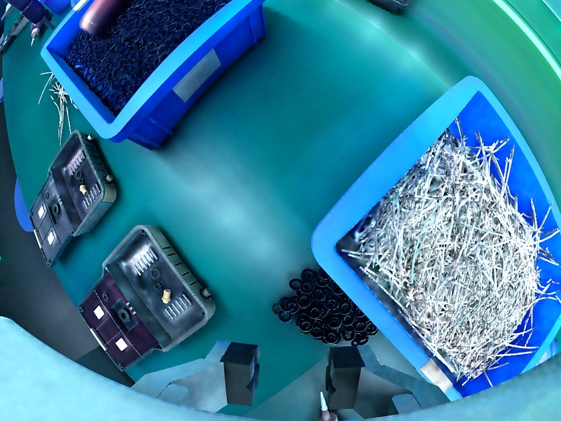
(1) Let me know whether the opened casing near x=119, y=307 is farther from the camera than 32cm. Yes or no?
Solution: no
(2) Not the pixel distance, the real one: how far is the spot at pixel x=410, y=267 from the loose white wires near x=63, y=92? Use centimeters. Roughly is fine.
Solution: 45cm
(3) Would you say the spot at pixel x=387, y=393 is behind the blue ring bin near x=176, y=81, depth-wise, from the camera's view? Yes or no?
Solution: no
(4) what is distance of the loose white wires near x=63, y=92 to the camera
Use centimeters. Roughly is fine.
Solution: 22cm
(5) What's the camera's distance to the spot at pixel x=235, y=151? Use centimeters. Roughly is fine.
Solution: 20cm
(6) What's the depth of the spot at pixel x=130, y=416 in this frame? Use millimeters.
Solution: 25mm
